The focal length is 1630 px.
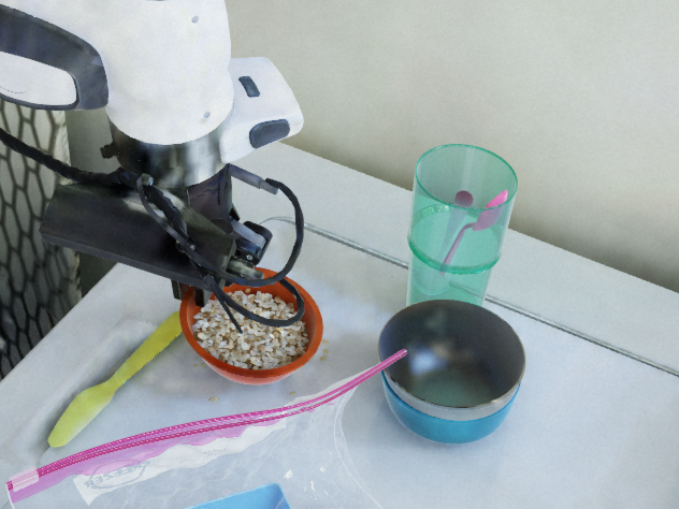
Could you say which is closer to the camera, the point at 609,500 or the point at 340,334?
the point at 609,500

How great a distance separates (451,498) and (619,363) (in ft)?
0.684

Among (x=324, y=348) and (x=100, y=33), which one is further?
(x=324, y=348)

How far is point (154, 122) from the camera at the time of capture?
106.7cm

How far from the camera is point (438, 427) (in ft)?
3.987

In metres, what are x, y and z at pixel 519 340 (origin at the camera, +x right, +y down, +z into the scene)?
(0.137, 0.066, 1.245)

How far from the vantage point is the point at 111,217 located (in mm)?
1099

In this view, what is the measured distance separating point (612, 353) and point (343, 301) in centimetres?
22.7

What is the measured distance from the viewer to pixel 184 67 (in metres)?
1.025

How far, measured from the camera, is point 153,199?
108.6 centimetres

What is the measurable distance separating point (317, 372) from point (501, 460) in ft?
0.542

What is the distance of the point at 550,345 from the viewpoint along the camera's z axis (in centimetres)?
133.7

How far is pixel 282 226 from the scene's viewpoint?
143.8 cm

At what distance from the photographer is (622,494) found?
1.222 metres

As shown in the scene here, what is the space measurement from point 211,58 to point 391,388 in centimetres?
32.0

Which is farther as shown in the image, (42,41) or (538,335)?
(538,335)

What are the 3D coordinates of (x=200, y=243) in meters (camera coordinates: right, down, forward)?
(-0.093, -0.008, 1.086)

